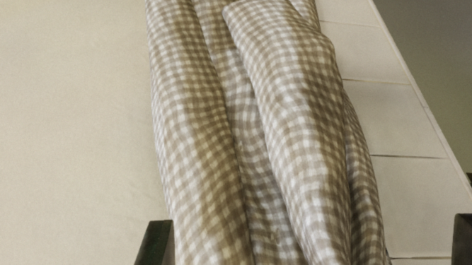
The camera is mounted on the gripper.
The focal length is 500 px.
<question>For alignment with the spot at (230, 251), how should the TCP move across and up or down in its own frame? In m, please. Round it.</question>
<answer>0.02 left and 0.07 down</answer>
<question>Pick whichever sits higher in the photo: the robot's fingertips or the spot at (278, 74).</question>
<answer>the spot at (278, 74)</answer>
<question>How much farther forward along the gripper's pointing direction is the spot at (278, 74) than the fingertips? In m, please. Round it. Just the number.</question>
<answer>0.21</answer>
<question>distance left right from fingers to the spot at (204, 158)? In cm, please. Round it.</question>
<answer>4 left</answer>
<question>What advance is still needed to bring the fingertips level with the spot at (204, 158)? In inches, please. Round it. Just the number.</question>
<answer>6</answer>
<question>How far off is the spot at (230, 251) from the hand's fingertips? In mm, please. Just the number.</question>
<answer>133</answer>
